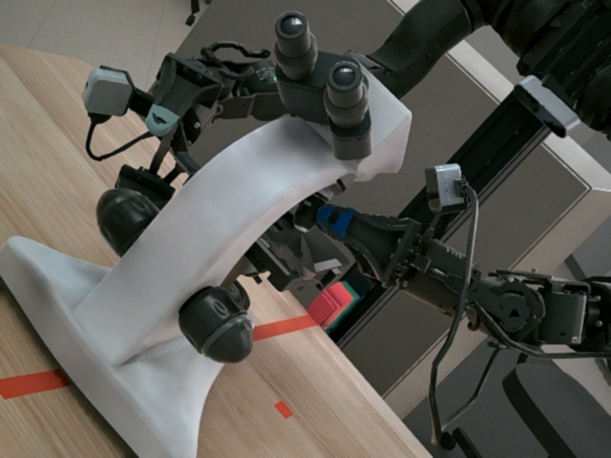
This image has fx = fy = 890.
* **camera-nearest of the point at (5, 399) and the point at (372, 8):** the point at (5, 399)
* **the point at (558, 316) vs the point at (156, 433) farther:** the point at (558, 316)
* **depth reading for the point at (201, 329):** 29.2 in
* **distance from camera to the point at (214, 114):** 38.4 in
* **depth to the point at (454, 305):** 32.7 in
